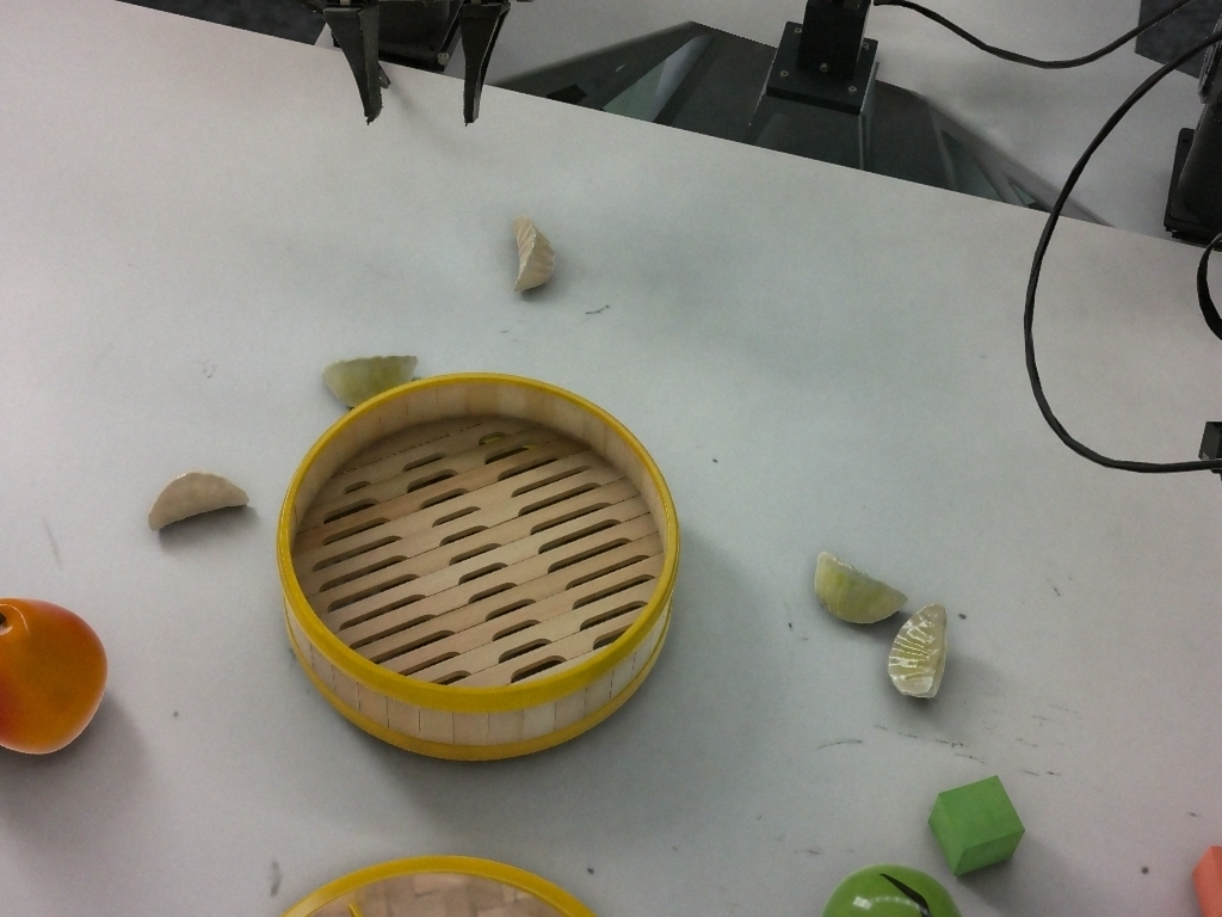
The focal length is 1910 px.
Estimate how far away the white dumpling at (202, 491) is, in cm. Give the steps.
Actual size ≈ 4.8 cm
Edge pixels: (151, 506), (233, 482)
Size in pixels = √((233 − 151)² + (506 − 482)²) = 85 px
Distance = focal length × actual size / size in pixels = 1910 × 4.8 / 85 = 107.9 cm
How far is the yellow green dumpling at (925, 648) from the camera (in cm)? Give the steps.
Actual size ≈ 3.1 cm
Edge pixels: (892, 643), (946, 652)
Size in pixels = √((946 − 892)² + (652 − 643)²) = 55 px
Distance = focal length × actual size / size in pixels = 1910 × 3.1 / 55 = 107.7 cm
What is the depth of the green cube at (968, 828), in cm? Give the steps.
Actual size ≈ 4.6 cm
Edge pixels: (938, 843), (1013, 806)
Size in pixels = √((1013 − 938)² + (843 − 806)²) = 84 px
Distance = focal length × actual size / size in pixels = 1910 × 4.6 / 84 = 104.6 cm
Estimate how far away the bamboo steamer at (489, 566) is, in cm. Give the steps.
Actual size ≈ 21.5 cm
Edge pixels: (278, 566), (679, 566)
Size in pixels = 679 − 278 = 401 px
Distance = focal length × actual size / size in pixels = 1910 × 21.5 / 401 = 102.4 cm
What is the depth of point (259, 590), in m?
1.088
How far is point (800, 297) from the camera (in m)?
1.245
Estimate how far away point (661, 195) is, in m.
1.294
